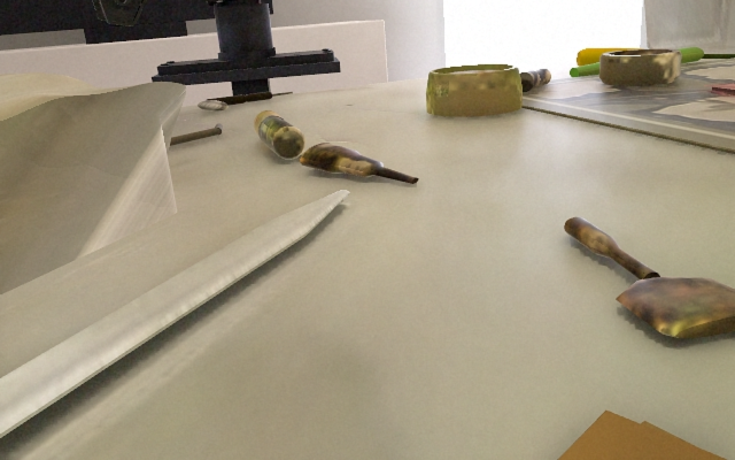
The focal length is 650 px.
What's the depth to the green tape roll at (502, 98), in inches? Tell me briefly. It's 13.2 inches away.
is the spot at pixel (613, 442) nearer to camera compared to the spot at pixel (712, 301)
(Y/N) Y
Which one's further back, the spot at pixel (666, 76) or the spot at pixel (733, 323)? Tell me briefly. Farther: the spot at pixel (666, 76)
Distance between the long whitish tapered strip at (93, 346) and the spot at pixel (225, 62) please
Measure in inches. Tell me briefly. My estimate is 25.9 inches.
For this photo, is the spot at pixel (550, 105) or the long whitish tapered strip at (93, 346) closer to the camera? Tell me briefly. The long whitish tapered strip at (93, 346) is in front.
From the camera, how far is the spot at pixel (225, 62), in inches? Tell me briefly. I'd say 28.6 inches.
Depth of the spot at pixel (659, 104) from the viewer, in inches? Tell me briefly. Its depth is about 12.7 inches.
